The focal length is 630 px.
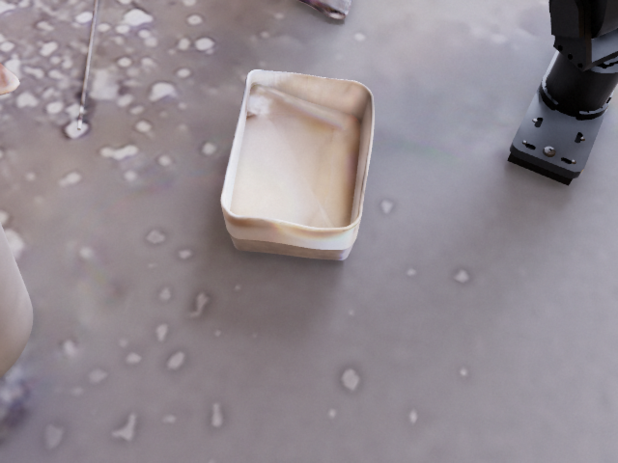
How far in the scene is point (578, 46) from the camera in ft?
1.823

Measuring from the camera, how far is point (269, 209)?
53.5 cm

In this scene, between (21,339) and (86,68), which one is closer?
(21,339)

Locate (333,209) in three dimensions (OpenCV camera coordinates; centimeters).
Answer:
(2.2, -1.9, 55.5)

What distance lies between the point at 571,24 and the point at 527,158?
12.4 centimetres

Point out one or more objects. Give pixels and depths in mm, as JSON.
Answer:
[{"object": "cream rectangular tub", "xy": [310, 143], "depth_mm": 578}, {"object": "long thin grey stick", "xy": [89, 56], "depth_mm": 681}]

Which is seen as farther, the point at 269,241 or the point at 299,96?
the point at 299,96

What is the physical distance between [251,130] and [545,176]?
0.955 ft

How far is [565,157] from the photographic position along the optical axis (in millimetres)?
592

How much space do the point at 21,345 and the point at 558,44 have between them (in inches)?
20.91

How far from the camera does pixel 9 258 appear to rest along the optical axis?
440 millimetres

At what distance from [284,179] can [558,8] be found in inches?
11.21

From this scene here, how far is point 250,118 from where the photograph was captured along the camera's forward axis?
1.870 feet

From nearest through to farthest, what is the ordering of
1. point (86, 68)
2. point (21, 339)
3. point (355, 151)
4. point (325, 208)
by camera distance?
point (21, 339) < point (325, 208) < point (355, 151) < point (86, 68)

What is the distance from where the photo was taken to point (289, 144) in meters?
0.571

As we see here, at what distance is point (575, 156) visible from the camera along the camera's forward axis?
0.593m

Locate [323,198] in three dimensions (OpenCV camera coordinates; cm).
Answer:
(1.2, -3.0, 55.6)

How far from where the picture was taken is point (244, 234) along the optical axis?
514 mm
